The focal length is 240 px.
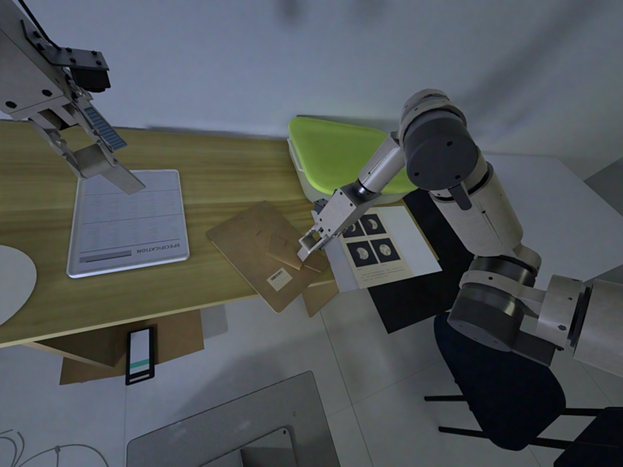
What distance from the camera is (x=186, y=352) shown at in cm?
87.1

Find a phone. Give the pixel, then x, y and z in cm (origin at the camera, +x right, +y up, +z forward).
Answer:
(138, 365), at (-57.2, -43.6, 79.7)

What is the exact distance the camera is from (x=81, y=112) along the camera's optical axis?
0.669ft

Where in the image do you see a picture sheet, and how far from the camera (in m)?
[367,252], 0.563 m

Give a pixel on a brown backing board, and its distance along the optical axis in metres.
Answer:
(278, 247), 0.496 metres

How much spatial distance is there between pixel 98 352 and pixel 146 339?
154 mm

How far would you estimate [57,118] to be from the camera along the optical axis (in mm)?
202

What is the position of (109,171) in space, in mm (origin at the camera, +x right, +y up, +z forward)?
(-200, 61, 238)

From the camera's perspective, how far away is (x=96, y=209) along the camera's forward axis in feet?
1.400

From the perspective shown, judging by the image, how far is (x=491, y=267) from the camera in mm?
336

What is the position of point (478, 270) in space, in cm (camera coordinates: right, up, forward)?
(23.8, -5.3, 34.3)

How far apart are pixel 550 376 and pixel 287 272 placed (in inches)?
44.21

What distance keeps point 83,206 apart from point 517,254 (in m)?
0.695

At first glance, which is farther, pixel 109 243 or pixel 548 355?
pixel 109 243

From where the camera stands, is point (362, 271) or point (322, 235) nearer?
point (322, 235)

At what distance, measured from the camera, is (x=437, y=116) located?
219 millimetres

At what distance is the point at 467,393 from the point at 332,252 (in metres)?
0.721

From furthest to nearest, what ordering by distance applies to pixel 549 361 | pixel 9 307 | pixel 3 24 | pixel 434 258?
pixel 434 258 → pixel 9 307 → pixel 549 361 → pixel 3 24

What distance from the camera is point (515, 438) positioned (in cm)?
73.2

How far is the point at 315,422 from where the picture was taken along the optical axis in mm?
710
